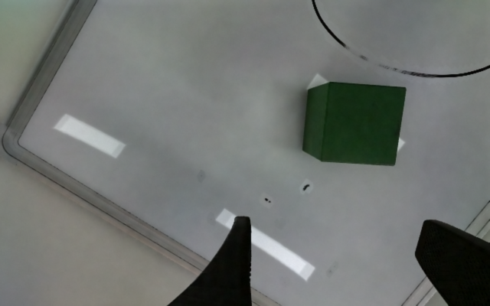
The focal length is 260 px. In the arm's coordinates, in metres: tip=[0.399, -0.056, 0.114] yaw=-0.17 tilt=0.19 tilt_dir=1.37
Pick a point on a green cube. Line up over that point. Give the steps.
Green cube: at (370, 112)
Where the gripper would land: (290, 179)
Gap right in the image ≈ 0.037 m
Gap up in the image ≈ 0.057 m
Image right, in the arm's axes = (cos(yaw), sin(yaw)) = (cos(-0.17), sin(-0.17)) = (0.986, -0.169)
Image up, in the arm's axes = (-sin(yaw), cos(yaw)) = (0.169, 0.986)
Move = gap right * image right + gap up * image up = 0.037 * (0.986, -0.169) + 0.057 * (0.169, 0.986) = (0.046, 0.050) m
Goal = tip + move = (0.399, -0.056) + (0.046, 0.050) = (0.445, -0.006) m
Distance to move = sqrt(0.046^2 + 0.050^2) = 0.068 m
Lined up to begin with (within 0.02 m)? 0.068 >= 0.02, so no
